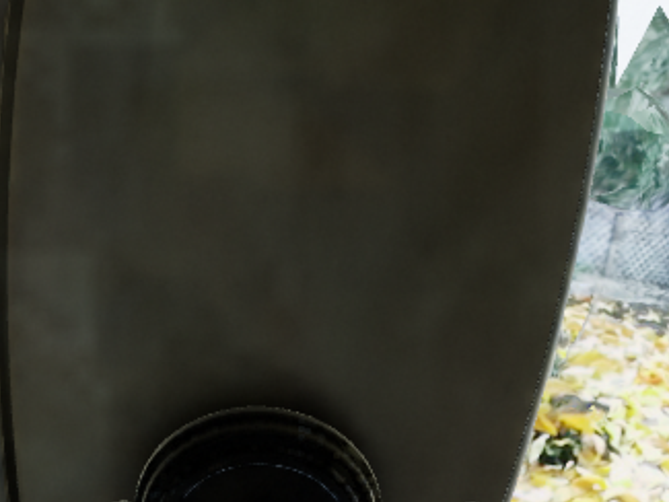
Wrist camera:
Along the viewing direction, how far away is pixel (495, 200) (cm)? roughly 14.2 centimetres
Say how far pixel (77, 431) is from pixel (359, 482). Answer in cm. roughly 7.0 centimetres
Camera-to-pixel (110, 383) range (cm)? roughly 14.3 centimetres
